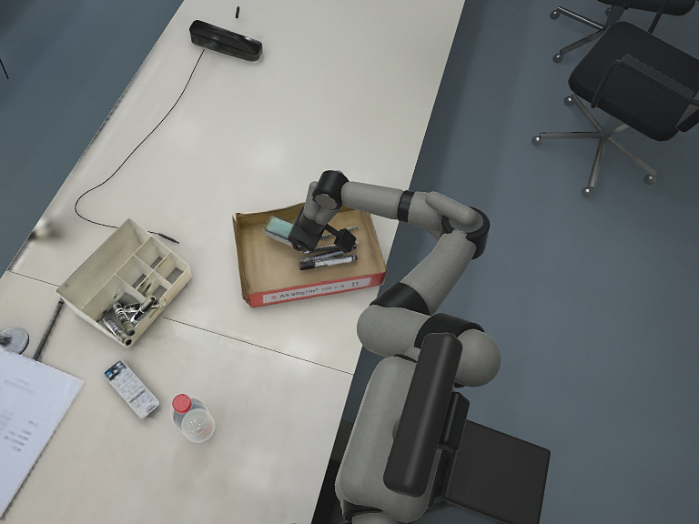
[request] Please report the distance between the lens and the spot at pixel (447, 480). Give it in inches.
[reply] 28.9 inches
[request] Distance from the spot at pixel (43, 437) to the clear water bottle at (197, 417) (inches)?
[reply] 14.7 inches
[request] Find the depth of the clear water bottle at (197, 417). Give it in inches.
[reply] 40.7 inches
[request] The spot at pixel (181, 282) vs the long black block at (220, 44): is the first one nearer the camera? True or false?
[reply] True
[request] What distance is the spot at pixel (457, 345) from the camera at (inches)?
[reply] 24.9 inches
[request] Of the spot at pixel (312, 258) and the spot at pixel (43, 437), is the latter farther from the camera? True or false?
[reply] False
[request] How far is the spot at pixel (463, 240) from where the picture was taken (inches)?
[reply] 39.4 inches
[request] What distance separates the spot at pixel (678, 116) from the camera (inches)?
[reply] 83.8 inches
